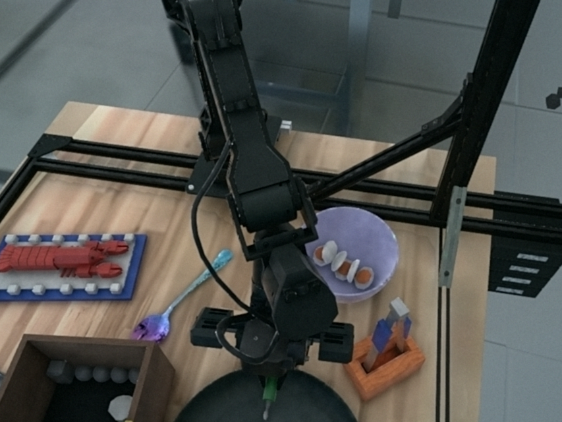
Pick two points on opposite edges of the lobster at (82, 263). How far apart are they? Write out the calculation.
True size ≈ 4.9 cm
Endpoints: (82, 246), (82, 278)
Size in the image = 278 − 246 = 32 px
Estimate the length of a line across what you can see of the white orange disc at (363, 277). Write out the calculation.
True size ≈ 3.9 cm
Endpoints: (349, 268), (371, 282)
Size in the image = √((371 − 349)² + (282 − 268)²) = 26 px
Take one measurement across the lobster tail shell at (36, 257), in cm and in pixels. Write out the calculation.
True size ≈ 6.3 cm
Endpoints: (11, 258), (53, 257)
Size in the image = √((53 − 11)² + (258 − 257)²) = 42 px
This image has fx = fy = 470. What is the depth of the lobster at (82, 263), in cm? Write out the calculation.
Distance from the camera = focal length × true size ÷ size in the image = 470 × 4.9 ÷ 32 = 72.0 cm
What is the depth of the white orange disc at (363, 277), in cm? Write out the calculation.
Distance from the camera = focal length × true size ÷ size in the image = 470 × 3.9 ÷ 26 = 70.5 cm
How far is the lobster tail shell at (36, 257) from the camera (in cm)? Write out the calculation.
Distance from the camera = focal length × true size ÷ size in the image = 470 × 6.3 ÷ 42 = 70.5 cm
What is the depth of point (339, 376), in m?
0.64
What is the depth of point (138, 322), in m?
0.69
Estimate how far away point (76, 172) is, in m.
0.85
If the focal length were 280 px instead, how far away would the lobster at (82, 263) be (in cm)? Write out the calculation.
Distance from the camera = focal length × true size ÷ size in the image = 280 × 4.9 ÷ 32 = 42.9 cm
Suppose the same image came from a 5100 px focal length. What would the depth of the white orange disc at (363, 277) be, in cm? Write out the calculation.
Distance from the camera = focal length × true size ÷ size in the image = 5100 × 3.9 ÷ 26 = 765.0 cm
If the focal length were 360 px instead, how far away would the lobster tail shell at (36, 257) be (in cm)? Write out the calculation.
Distance from the camera = focal length × true size ÷ size in the image = 360 × 6.3 ÷ 42 = 54.0 cm
